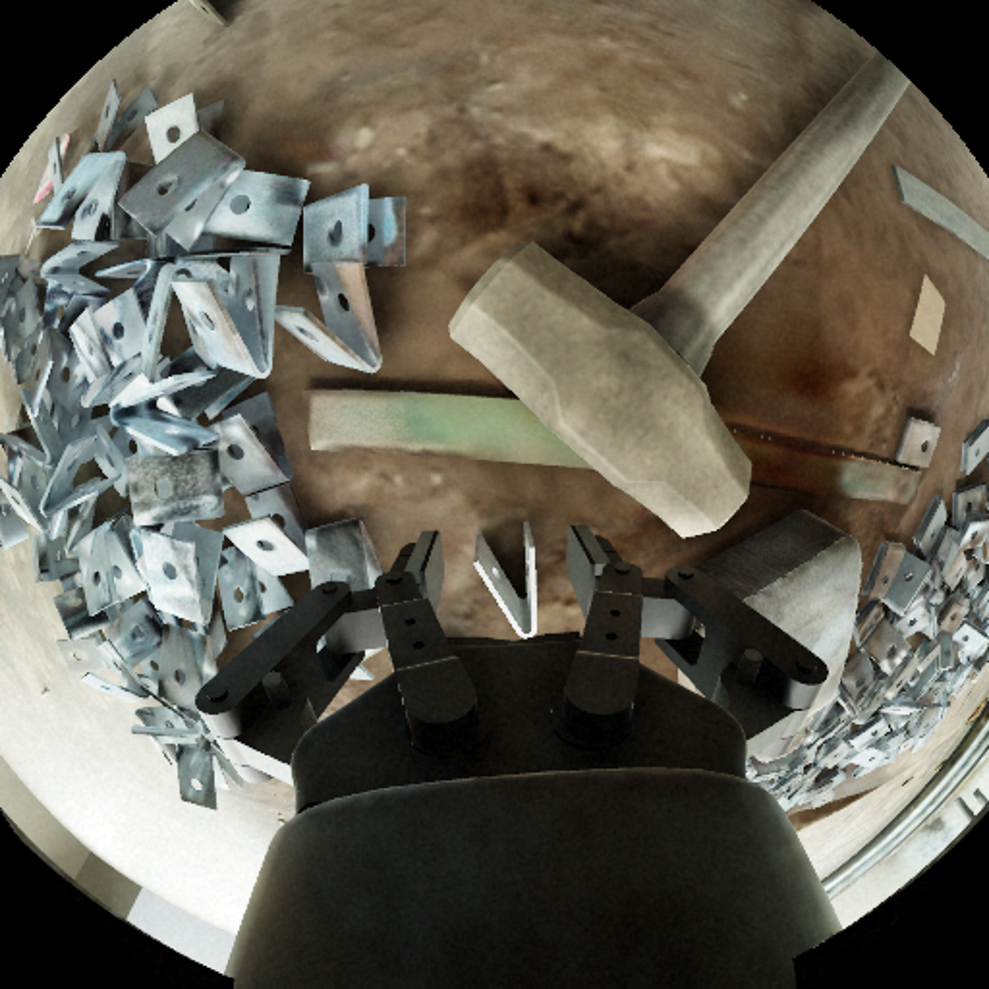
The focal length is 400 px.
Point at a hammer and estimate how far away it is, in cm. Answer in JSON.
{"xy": [566, 348], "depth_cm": 10.8}
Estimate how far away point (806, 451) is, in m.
0.162
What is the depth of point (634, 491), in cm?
13.2
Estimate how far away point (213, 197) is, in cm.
9.5
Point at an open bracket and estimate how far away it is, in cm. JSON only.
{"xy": [188, 593], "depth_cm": 13.1}
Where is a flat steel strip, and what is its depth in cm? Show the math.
Position in the image: (451, 416)
Edge pixels: (446, 457), (450, 394)
Size in pixels = √((450 - 446)² + (457 - 394)²) = 63 px
Physical size ≈ 2.6 cm
Distance = focal length · physical size / size in pixels = 400 · 2.6 / 63 = 16.5 cm
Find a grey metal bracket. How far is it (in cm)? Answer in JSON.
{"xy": [522, 621], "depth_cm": 17.2}
